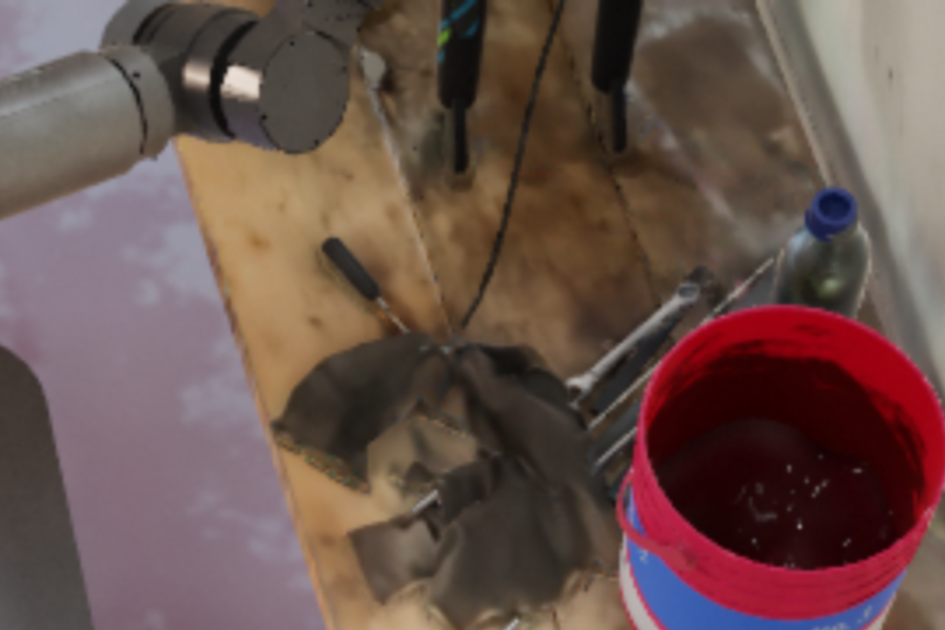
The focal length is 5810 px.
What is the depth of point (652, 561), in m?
3.76
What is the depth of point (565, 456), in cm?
388.9
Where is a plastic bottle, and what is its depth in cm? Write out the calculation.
Pixel: (796, 281)
Edge pixels: (784, 253), (871, 269)
Apparent span = √((871 - 784)² + (269 - 253)²) = 88 px
True span ≈ 5.8 cm
Distance = focal length · true span / apparent span = 5810 · 5.8 / 88 = 382.9 cm
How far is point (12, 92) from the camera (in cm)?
335.0
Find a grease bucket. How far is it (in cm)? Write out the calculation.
Pixel: (743, 463)
Edge pixels: (633, 456), (916, 551)
Apparent span = √((916 - 633)² + (551 - 456)²) = 299 px
True span ≈ 19.0 cm
Distance = focal length · true span / apparent span = 5810 · 19.0 / 299 = 369.2 cm
